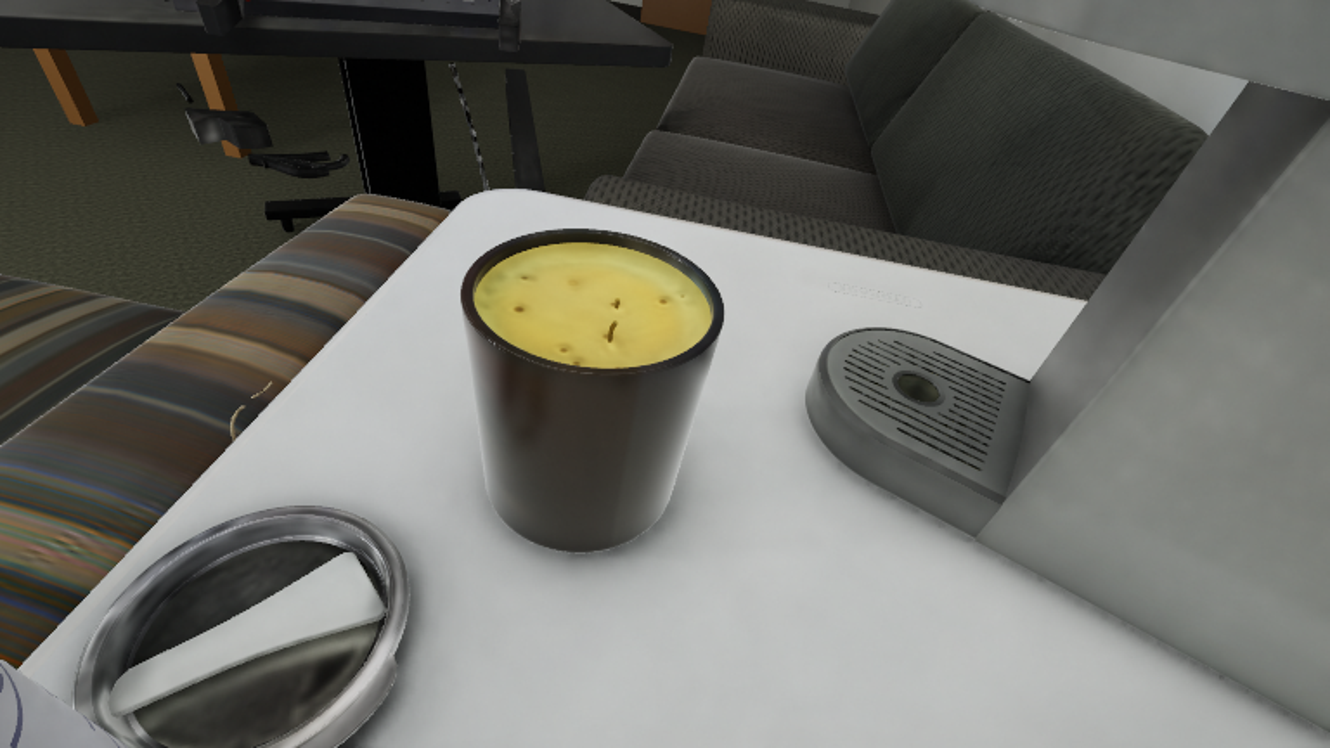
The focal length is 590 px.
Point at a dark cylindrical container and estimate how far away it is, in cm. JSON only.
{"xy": [560, 466], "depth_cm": 20.0}
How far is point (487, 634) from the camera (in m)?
0.211
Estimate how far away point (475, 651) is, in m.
0.206
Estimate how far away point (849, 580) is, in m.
0.249
